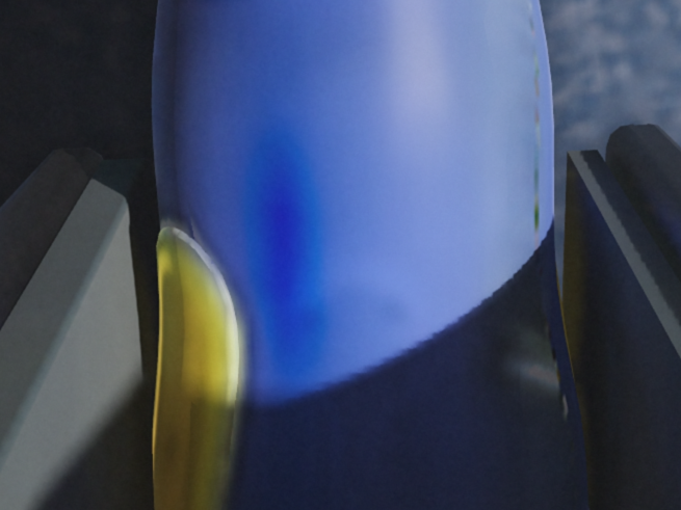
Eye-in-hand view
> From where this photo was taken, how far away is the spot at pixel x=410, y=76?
About 2.2 inches from the camera.
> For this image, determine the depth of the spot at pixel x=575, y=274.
Maybe 2.8 inches.
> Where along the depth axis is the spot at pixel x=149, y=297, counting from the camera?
The depth is 2.8 inches.
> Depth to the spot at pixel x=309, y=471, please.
Close to 2.4 inches.
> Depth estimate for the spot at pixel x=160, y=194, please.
Close to 2.5 inches.
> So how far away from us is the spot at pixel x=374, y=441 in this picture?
The camera is 2.4 inches from the spot at pixel x=374, y=441.
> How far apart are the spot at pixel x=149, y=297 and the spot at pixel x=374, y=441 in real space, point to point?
approx 0.8 inches
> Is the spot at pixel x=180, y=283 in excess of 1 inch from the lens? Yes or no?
Yes.
